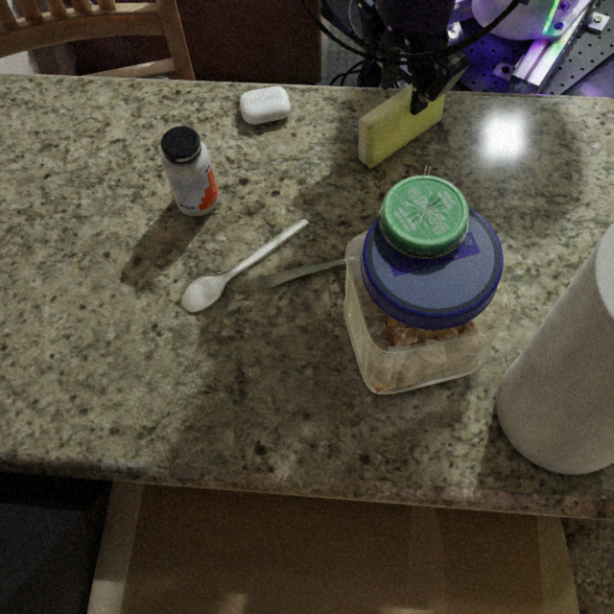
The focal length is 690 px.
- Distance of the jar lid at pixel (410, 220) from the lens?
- The depth is 55.7 cm.
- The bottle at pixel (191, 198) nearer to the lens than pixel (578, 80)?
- yep
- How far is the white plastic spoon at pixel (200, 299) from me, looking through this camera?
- Close to 73.1 cm.
